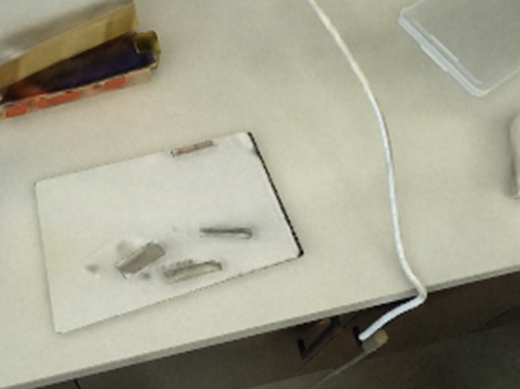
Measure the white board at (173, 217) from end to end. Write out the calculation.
Physical span ≈ 31.7 cm
Edge pixels: (45, 258), (274, 186)
Span in pixels = √((274 − 45)² + (258 − 186)²) = 240 px
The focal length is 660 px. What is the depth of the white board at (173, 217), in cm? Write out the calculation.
Distance = focal length × physical span ÷ span in pixels = 660 × 31.7 ÷ 240 = 87.2 cm
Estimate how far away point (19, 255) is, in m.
0.83
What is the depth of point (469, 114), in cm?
101.5
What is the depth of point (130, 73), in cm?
92.1
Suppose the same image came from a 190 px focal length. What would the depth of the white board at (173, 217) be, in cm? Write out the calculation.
Distance = focal length × physical span ÷ span in pixels = 190 × 31.7 ÷ 240 = 25.1 cm
